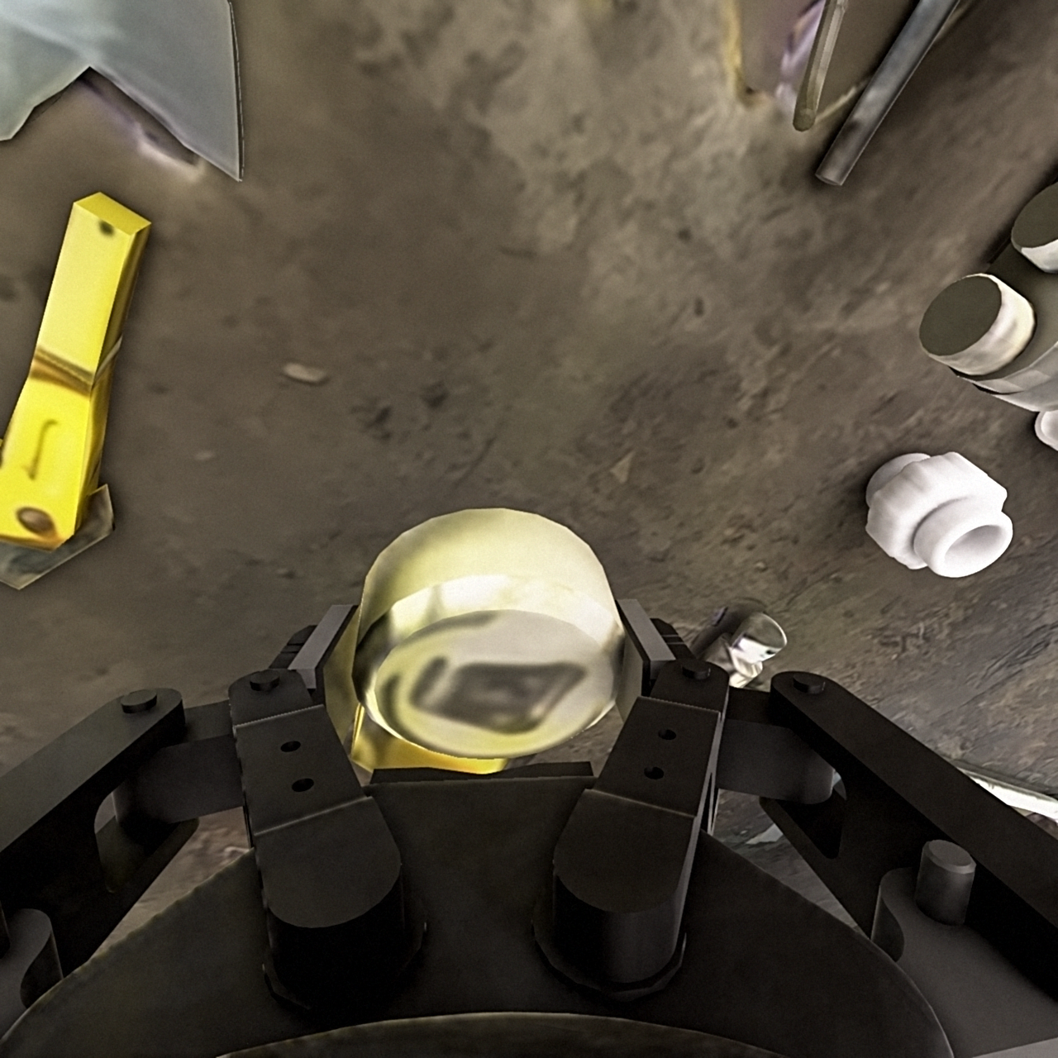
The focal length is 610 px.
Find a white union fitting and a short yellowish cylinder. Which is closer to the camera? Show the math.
White union fitting: at (946, 489), depth ~ 32.0 cm
Short yellowish cylinder: at (456, 685), depth ~ 13.2 cm
Depths: 13.2 < 32.0
Closer to the camera: short yellowish cylinder
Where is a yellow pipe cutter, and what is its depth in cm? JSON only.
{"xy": [50, 402], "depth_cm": 25.5}
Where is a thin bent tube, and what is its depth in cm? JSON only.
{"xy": [829, 27], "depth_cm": 17.1}
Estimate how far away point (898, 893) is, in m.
0.073
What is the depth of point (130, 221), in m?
0.229
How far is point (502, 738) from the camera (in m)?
0.146
